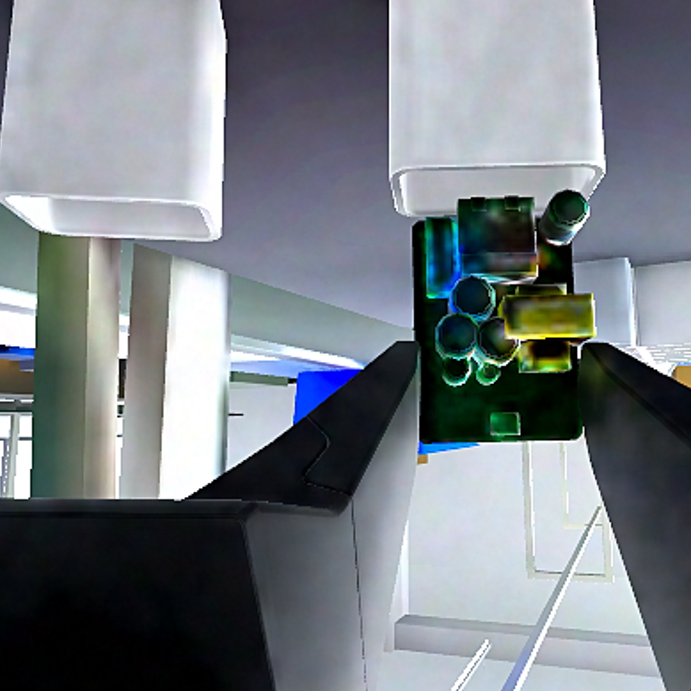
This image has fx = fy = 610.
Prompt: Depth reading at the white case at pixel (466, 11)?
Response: 100 mm

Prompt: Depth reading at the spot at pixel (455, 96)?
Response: 99 mm

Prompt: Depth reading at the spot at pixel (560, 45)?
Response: 97 mm

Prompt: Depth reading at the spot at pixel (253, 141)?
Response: 195 mm

